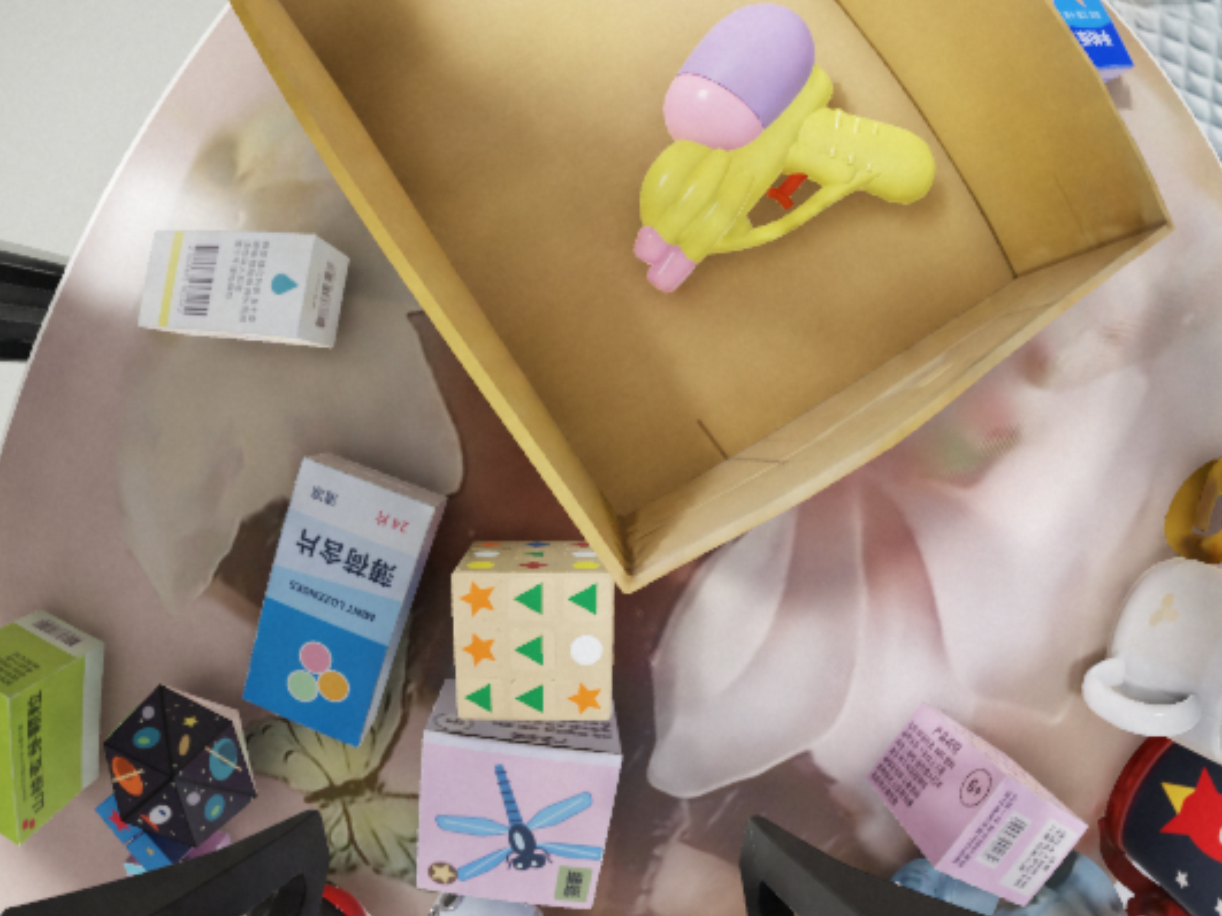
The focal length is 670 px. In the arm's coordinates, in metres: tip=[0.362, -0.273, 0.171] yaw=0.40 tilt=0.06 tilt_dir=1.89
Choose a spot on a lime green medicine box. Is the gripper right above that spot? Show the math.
Lime green medicine box: pixel (5, 687)
Where the gripper would land: (542, 694)
Error right in the image ~ -0.210 m
Error up in the image ~ -0.006 m
Image right, in the arm's axes = (cos(yaw), sin(yaw)) = (cos(0.40), sin(0.40)) = (0.921, 0.389)
Image up, in the arm's axes = (-sin(yaw), cos(yaw)) = (-0.389, 0.921)
Move = error right * image right + error up * image up = -0.210 * (0.921, 0.389) + (-0.006) * (-0.389, 0.921) = (-0.191, -0.087) m
Target = tip + move = (0.362, -0.273) + (-0.191, -0.087) = (0.171, -0.360) m
Length of the move = sqrt((-0.191)**2 + (-0.087)**2) = 0.210 m
Lined up (within 0.02 m)? 0.210 >= 0.02, so no
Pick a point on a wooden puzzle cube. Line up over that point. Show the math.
Wooden puzzle cube: pixel (523, 615)
Where the gripper would land: (542, 694)
Error right in the image ~ -0.005 m
Error up in the image ~ 0.026 m
Image right, in the arm's axes = (cos(yaw), sin(yaw)) = (cos(0.40), sin(0.40)) = (0.921, 0.389)
Image up, in the arm's axes = (-sin(yaw), cos(yaw)) = (-0.389, 0.921)
Move = error right * image right + error up * image up = -0.005 * (0.921, 0.389) + 0.026 * (-0.389, 0.921) = (-0.015, 0.022) m
Target = tip + move = (0.362, -0.273) + (-0.015, 0.022) = (0.347, -0.251) m
Length of the move = sqrt((-0.015)**2 + 0.022**2) = 0.027 m
Lined up before moving (within 0.02 m)? 0.027 >= 0.02, so no
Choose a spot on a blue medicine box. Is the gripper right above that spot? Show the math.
Blue medicine box: pixel (332, 650)
Where the gripper would land: (542, 694)
Error right in the image ~ -0.076 m
Error up in the image ~ 0.004 m
Image right, in the arm's axes = (cos(yaw), sin(yaw)) = (cos(0.40), sin(0.40)) = (0.921, 0.389)
Image up, in the arm's axes = (-sin(yaw), cos(yaw)) = (-0.389, 0.921)
Move = error right * image right + error up * image up = -0.076 * (0.921, 0.389) + 0.004 * (-0.389, 0.921) = (-0.072, -0.026) m
Target = tip + move = (0.362, -0.273) + (-0.072, -0.026) = (0.290, -0.299) m
Length of the move = sqrt((-0.072)**2 + (-0.026)**2) = 0.077 m
Lined up (within 0.02 m)? 0.077 >= 0.02, so no
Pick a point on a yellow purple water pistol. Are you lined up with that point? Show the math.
Yellow purple water pistol: pixel (765, 109)
Where the gripper would land: (542, 694)
Error right in the image ~ 0.073 m
Error up in the image ~ 0.192 m
Image right, in the arm's axes = (cos(yaw), sin(yaw)) = (cos(0.40), sin(0.40)) = (0.921, 0.389)
Image up, in the arm's axes = (-sin(yaw), cos(yaw)) = (-0.389, 0.921)
Move = error right * image right + error up * image up = 0.073 * (0.921, 0.389) + 0.192 * (-0.389, 0.921) = (-0.007, 0.205) m
Target = tip + move = (0.362, -0.273) + (-0.007, 0.205) = (0.355, -0.068) m
Length of the move = sqrt((-0.007)**2 + 0.205**2) = 0.205 m
Lined up (within 0.02 m)? 0.205 >= 0.02, so no
